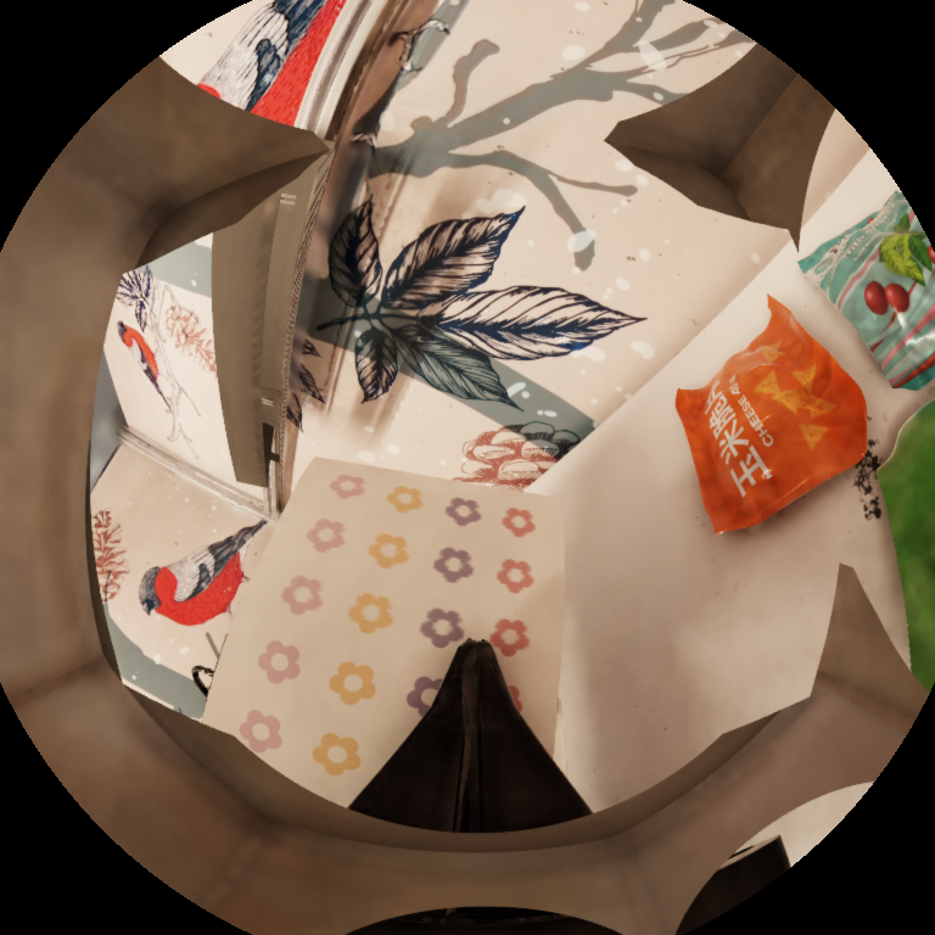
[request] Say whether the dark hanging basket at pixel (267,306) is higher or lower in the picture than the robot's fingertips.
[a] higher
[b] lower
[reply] a
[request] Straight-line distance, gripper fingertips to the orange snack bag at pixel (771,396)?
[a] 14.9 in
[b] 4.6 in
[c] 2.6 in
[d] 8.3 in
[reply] d
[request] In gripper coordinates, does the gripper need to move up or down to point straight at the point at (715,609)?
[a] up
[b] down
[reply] b
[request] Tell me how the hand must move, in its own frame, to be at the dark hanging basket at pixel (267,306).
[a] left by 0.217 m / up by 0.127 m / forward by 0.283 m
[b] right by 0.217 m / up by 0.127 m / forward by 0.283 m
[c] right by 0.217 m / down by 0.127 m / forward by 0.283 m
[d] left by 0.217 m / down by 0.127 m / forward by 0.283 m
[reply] a
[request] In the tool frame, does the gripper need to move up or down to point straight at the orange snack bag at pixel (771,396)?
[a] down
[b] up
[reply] b
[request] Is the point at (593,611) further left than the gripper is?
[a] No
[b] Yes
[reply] a
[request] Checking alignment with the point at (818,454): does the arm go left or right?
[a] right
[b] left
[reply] a
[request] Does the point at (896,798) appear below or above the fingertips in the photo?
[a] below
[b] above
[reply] a
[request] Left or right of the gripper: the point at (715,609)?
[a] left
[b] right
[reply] b
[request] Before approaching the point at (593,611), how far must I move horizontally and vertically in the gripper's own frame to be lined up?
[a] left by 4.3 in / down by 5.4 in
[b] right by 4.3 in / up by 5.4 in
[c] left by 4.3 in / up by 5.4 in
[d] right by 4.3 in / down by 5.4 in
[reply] d
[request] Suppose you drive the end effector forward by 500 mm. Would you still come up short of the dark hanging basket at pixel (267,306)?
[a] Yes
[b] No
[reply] b
